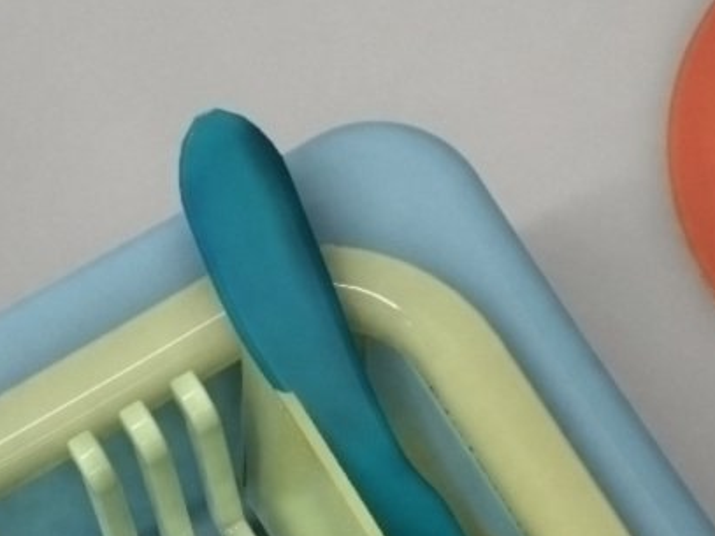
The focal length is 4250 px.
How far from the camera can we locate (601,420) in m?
0.574

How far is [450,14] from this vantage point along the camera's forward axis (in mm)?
710

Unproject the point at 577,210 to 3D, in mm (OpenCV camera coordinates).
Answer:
(36, -9, 694)

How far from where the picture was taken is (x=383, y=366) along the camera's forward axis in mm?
590

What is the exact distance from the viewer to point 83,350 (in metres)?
0.573

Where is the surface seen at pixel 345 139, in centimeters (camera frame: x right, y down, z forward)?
(-0.2, -1.8, 59.3)

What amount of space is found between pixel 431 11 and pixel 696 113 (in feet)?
0.161

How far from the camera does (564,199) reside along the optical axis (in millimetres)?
695

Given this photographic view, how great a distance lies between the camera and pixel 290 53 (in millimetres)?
709

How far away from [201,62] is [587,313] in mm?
79

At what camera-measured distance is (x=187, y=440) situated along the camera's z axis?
0.610m

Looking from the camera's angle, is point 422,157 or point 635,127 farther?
point 635,127

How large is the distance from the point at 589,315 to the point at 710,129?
0.120 ft

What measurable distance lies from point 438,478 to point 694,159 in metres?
0.114

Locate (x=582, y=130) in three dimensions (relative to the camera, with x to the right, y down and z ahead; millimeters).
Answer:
(37, -23, 700)

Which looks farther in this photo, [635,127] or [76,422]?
[635,127]

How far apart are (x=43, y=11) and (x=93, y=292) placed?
0.452 ft

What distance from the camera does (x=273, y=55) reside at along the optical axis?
2.325 feet

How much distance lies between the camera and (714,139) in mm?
690

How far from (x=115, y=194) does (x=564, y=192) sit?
0.242 ft

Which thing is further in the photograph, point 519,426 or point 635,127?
point 635,127
